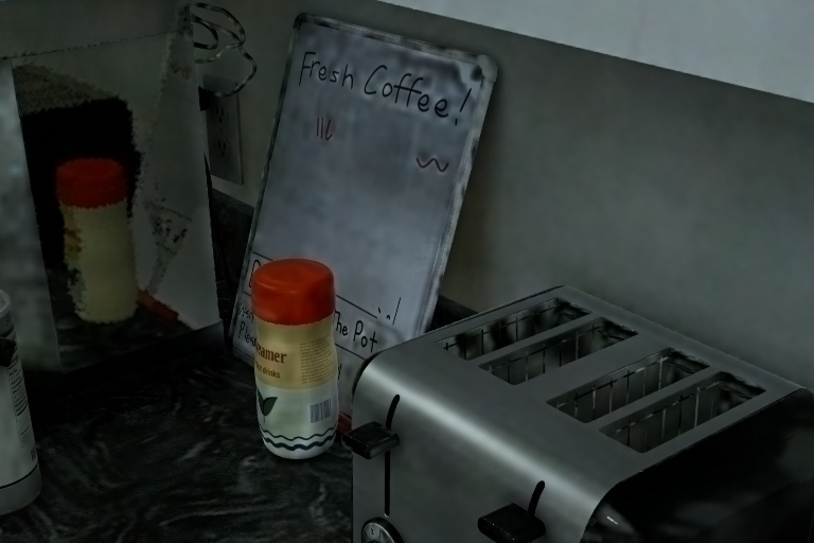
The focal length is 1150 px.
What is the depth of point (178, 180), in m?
1.107
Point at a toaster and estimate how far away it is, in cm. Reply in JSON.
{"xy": [636, 463], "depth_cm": 70.4}
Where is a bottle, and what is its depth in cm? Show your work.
Location: (312, 410)
Opposite edges: (256, 387), (336, 384)
Apparent size = sqrt((336 - 256)**2 + (387 - 384)**2) = 80 px
Actual size ~ 7.2 cm
Depth = focal length * actual size / apparent size = 1150 * 7.2 / 80 = 103.5 cm
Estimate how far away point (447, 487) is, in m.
0.772
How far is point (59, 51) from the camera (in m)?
0.983
